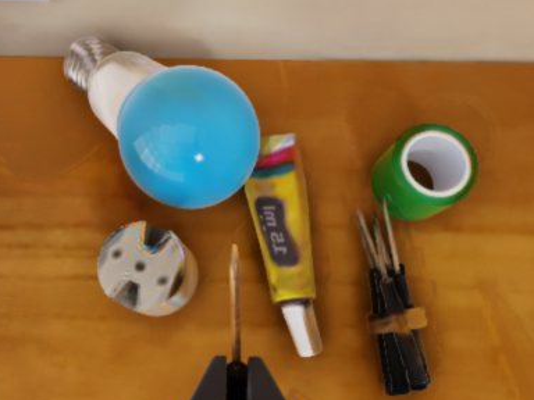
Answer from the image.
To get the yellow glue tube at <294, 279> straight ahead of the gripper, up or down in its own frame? down
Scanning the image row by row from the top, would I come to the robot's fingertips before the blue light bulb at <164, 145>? no
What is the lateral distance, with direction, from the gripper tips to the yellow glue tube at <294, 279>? 2.4 centimetres to the right
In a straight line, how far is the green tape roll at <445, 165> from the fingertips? 14.5 centimetres
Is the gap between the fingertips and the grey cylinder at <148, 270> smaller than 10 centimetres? yes
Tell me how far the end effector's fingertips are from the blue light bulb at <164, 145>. 8.5 centimetres
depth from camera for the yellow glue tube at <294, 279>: 18.2 centimetres
